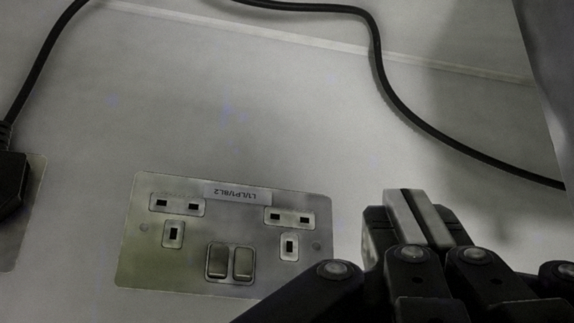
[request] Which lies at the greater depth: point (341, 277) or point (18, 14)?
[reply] point (18, 14)
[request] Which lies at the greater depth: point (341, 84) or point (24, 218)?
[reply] point (341, 84)
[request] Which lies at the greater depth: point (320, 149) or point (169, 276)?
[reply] point (320, 149)
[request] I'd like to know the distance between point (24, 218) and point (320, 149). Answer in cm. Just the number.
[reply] 22.0
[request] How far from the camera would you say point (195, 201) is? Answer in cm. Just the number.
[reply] 37.9
